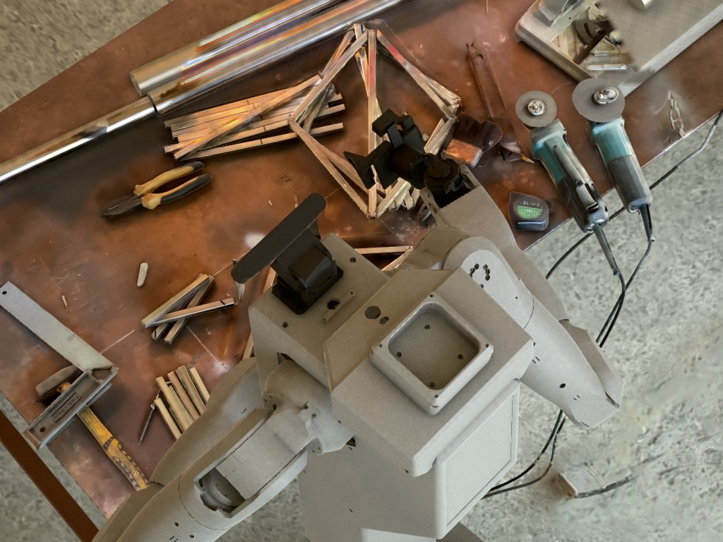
camera to the teal angle grinder at (602, 132) distance pls -> It's 4.59m away.
Does the gap between the lens and the shiny steel pipes at (184, 96) exceed 11m? True or false? -> false
Give the 3D distance separating the grey try square at (97, 377) and the yellow handled hammer at (136, 480). -> That's roughly 0.21m.
What's the z-distance of the grey try square at (97, 377) from the camera? -> That's 4.40m.
Check which of the surface at (695, 13) and the surface at (470, 452) is farther from the camera. -> Looks like the surface at (695, 13).
Between the surface at (233, 34) and the surface at (531, 333), which is at greater depth? -> The surface at (233, 34) is more distant.
between the surface at (355, 401) and the surface at (406, 159) which is further from camera -> It's the surface at (406, 159).
The surface at (567, 387) closer than 2m to the lens? True or false? -> false
